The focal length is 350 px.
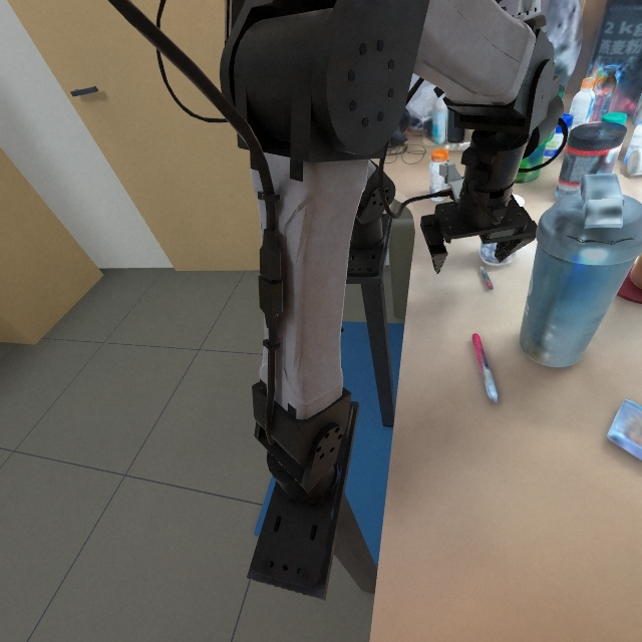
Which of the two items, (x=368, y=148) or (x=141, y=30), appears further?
(x=368, y=148)

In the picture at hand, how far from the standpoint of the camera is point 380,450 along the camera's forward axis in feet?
3.821

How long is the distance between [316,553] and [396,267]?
1.119 m

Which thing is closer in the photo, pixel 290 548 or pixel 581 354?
pixel 290 548

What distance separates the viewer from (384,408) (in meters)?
1.117

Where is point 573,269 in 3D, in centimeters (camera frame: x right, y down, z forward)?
(25.3, -5.2, 35.4)

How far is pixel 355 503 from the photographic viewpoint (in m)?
1.069

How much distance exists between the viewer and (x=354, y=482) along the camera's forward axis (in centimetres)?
111.2

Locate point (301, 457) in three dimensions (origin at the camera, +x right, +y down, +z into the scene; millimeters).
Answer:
(-17, 117, 301)

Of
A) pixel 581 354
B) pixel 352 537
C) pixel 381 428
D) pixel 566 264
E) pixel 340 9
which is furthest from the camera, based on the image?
pixel 381 428

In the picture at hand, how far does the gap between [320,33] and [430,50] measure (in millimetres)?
108

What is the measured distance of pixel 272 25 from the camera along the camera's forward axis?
0.181m

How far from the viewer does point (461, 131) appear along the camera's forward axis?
0.971 metres

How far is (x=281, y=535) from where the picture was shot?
14.29 inches

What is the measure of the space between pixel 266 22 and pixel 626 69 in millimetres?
1093

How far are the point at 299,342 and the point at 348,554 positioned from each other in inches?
19.76

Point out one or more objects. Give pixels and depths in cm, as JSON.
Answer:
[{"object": "shaker bottle", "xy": [570, 319], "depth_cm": 39.7}]

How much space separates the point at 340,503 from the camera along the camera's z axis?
383mm
